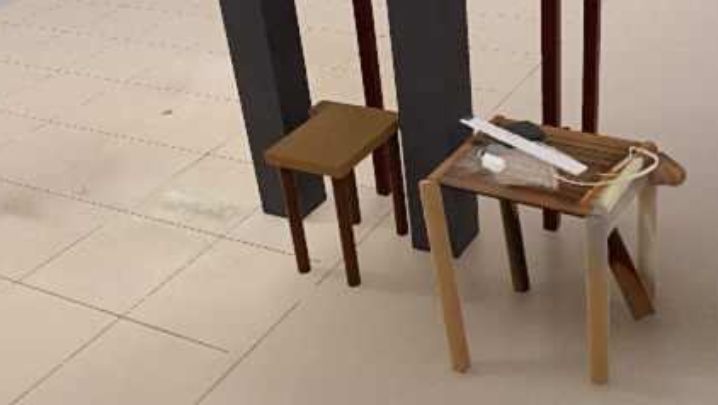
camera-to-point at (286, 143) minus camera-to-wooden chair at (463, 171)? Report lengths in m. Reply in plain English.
From the camera, the point at (286, 143) is more distant than the wooden chair at (463, 171) by 0.33 m.

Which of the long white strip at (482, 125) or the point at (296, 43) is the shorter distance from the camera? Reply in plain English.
In this photo, of the long white strip at (482, 125) and the point at (296, 43), the one closer to the camera is the long white strip at (482, 125).

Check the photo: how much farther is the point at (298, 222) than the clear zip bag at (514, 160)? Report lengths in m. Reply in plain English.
From the camera, the point at (298, 222) is more distant than the clear zip bag at (514, 160) by 0.39 m.

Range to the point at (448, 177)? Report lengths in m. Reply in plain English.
The distance between the lens and the point at (448, 177) is 1.82 m.

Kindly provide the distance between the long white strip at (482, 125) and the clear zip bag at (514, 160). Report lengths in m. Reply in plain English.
In the real scene, the long white strip at (482, 125) and the clear zip bag at (514, 160) are separated by 0.15 m, point to point.

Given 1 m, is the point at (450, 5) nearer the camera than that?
no

